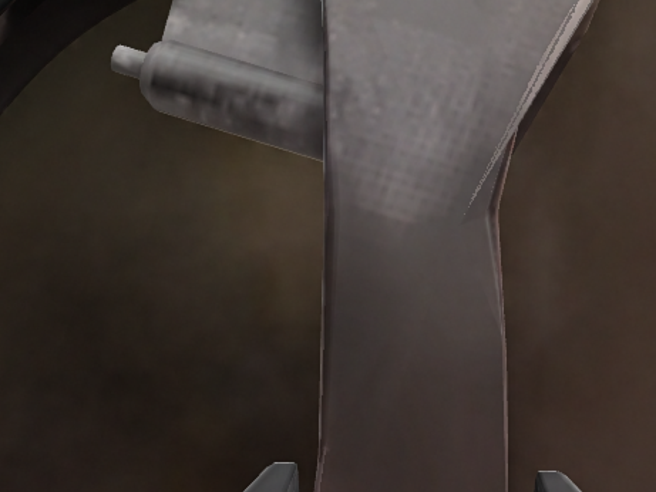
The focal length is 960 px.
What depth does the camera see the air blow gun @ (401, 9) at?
I'd estimate 120 millimeters.
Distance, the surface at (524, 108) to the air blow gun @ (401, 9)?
Roughly 20 millimeters.
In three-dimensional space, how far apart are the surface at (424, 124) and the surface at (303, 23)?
That's roughly 23 millimeters.
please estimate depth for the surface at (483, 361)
Close to 108 millimeters.
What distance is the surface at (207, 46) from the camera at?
Maybe 125 millimeters.
